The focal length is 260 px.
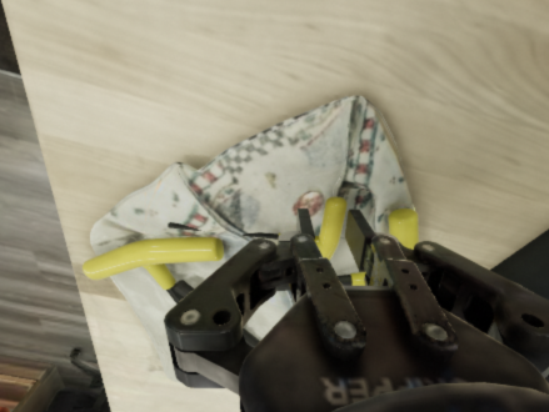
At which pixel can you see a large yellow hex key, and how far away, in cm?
[128,259], 21.2 cm

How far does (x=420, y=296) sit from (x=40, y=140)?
25.0cm

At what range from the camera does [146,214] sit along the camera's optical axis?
0.19 m

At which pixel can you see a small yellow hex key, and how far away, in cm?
(328,234), 18.8 cm

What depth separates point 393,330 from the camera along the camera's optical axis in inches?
3.12

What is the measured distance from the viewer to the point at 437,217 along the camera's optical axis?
0.641ft

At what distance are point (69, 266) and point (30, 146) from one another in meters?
0.73

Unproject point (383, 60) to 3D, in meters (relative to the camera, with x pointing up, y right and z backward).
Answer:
(0.081, 0.061, -0.148)

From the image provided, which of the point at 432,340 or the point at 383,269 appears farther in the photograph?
the point at 383,269

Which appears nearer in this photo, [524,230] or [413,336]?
[413,336]

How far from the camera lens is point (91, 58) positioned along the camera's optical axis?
162 mm

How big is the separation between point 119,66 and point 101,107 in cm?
3.1

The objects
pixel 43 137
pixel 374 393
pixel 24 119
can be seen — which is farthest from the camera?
pixel 24 119

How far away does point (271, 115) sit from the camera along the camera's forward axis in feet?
0.55

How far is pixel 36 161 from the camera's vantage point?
1223mm

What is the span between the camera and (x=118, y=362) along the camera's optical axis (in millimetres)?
347

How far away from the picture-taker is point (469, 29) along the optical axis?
137mm

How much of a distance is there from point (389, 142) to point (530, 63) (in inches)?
3.22

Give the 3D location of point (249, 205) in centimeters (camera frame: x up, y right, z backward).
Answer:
(0.0, -1.7, -18.1)
